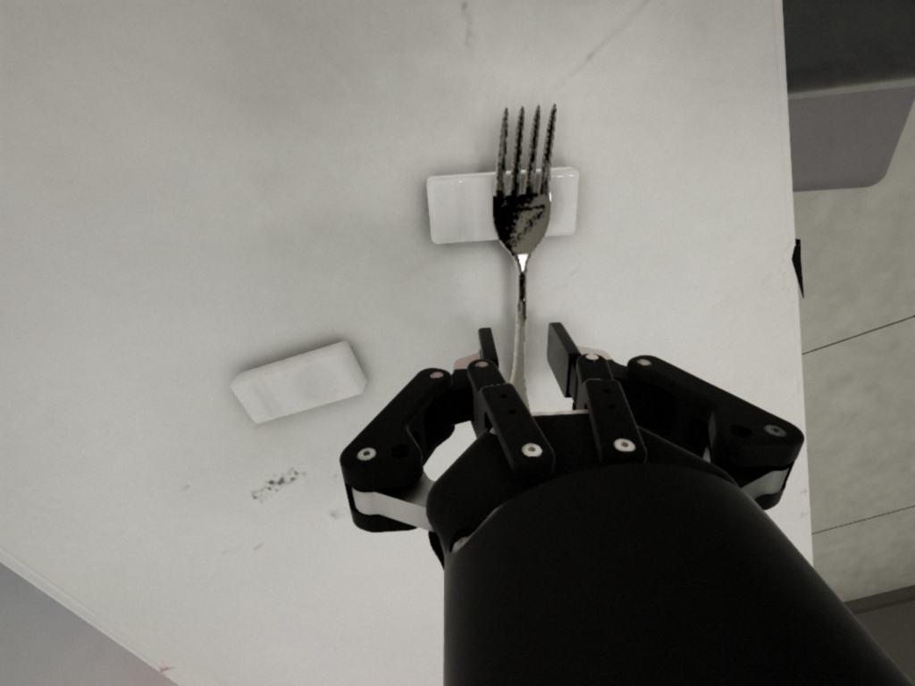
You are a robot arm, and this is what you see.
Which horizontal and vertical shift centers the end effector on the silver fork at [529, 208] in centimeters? right by 0.2; up by 6.5
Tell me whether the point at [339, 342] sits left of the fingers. yes
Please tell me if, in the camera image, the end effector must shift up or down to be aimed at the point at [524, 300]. up
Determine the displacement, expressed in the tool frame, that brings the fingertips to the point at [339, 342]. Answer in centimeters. left by 9.8; down by 1.0; forward by 2.5
